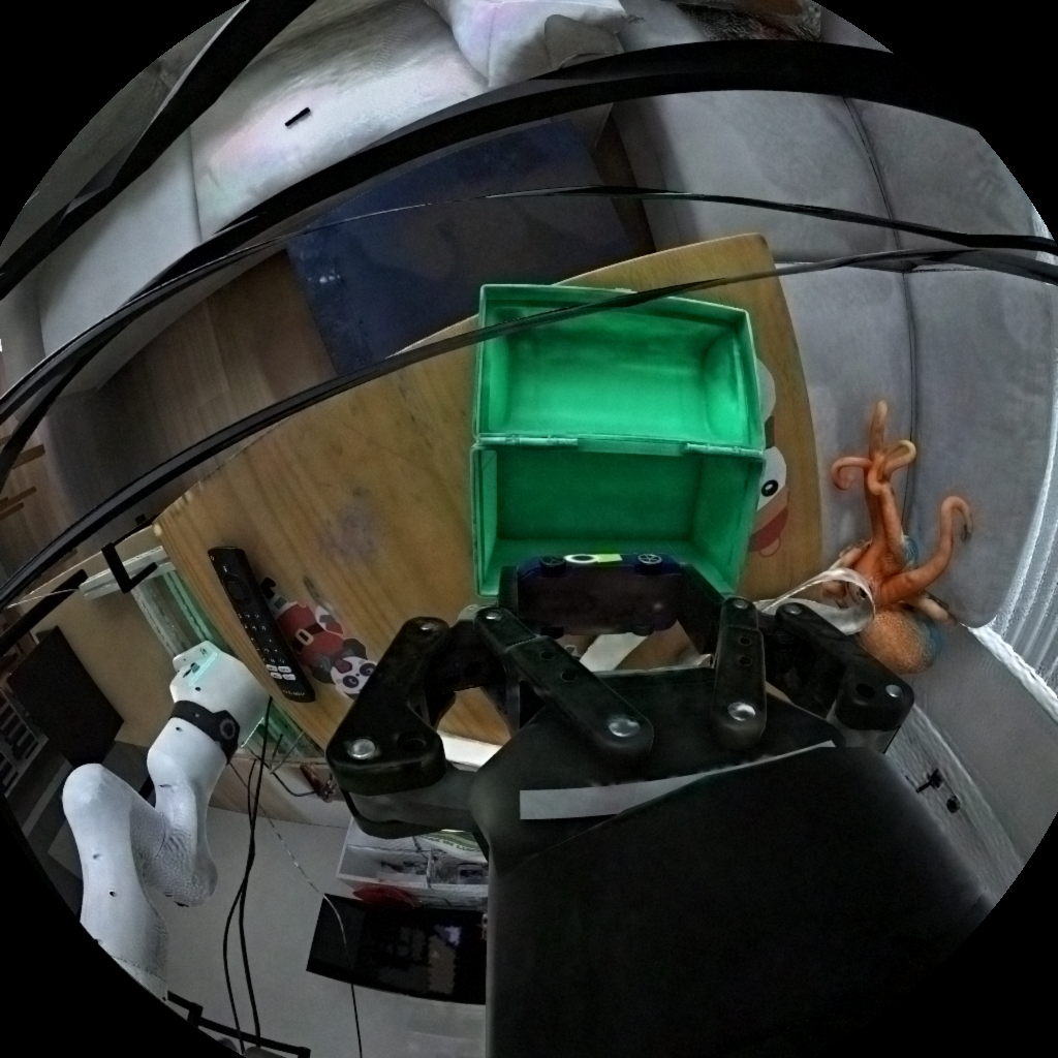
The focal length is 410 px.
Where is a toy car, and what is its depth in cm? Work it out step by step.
Location: (542, 591)
Edge pixels: (598, 553), (601, 634)
Apparent size = sqrt((601 - 598)^2 + (634 - 553)^2) = 81 px
True size ≈ 3.3 cm
Distance = focal length * true size / apparent size = 410 * 3.3 / 81 = 16.7 cm
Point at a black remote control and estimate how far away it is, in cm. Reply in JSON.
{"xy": [263, 630], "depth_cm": 26.6}
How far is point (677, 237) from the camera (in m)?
0.733
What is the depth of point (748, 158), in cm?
50.1
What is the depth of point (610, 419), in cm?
20.7
